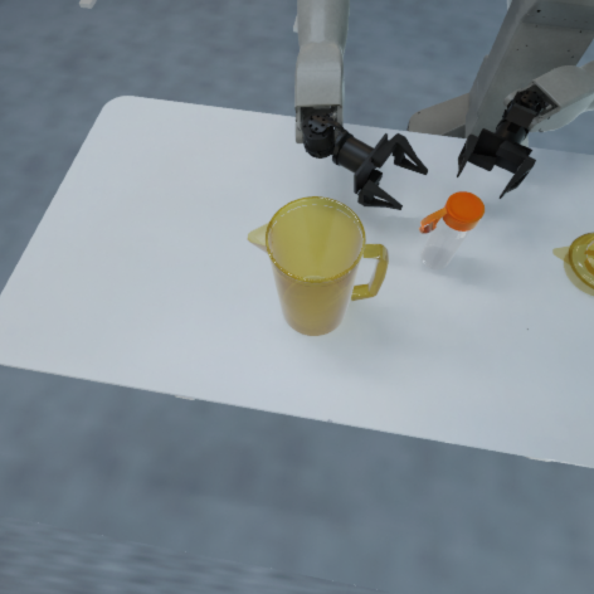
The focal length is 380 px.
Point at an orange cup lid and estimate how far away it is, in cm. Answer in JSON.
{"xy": [458, 205], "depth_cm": 68.8}
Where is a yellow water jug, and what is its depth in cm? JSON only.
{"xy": [322, 256], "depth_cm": 75.7}
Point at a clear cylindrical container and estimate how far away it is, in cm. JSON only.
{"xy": [439, 254], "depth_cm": 78.5}
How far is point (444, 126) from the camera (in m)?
1.475
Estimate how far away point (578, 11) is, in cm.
83.5
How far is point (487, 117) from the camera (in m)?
1.151
